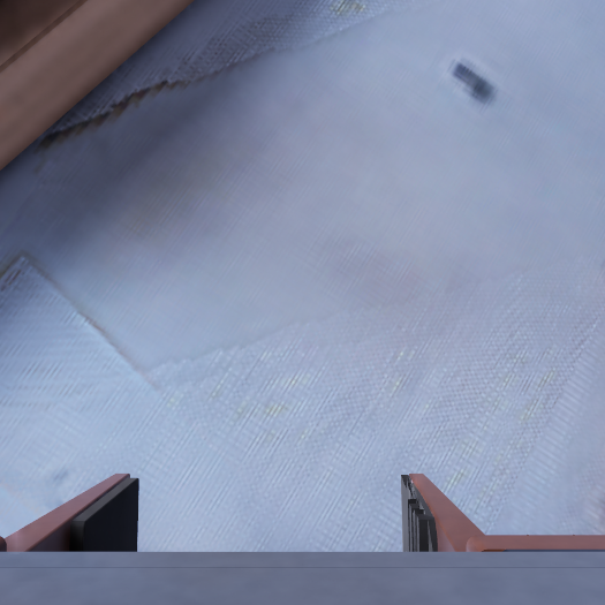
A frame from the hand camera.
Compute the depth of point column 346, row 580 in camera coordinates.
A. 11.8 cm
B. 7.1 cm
B.
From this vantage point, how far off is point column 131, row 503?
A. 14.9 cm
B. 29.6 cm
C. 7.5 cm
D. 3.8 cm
A.
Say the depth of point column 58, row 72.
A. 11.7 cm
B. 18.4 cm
B.
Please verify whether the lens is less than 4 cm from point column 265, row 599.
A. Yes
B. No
B.
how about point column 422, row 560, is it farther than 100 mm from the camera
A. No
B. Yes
A.
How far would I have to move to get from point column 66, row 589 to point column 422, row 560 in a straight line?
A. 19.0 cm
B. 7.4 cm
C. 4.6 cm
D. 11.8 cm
C.
